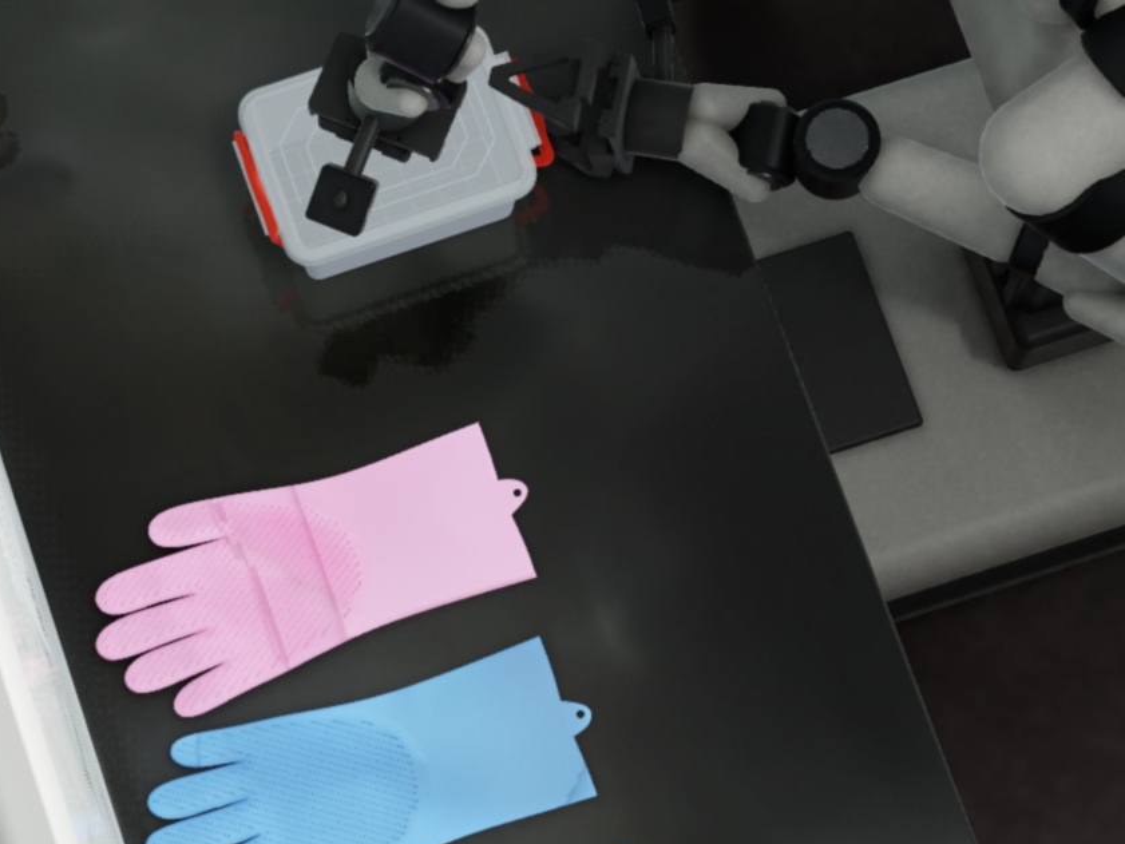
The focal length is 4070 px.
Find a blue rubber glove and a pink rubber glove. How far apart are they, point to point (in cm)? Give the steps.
Blue rubber glove: pixel (355, 800), depth ≈ 300.8 cm
Pink rubber glove: pixel (286, 610), depth ≈ 304.3 cm
Offset across the image ≈ 14.9 cm
Depth offset = 304.3 − 300.8 = 3.5 cm
Distance = √(offset across the image² + depth offset²) = √(14.9² + 3.5²) = 15.3 cm
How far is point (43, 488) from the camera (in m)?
3.074
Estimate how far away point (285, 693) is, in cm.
303.6
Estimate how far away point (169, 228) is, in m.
3.126
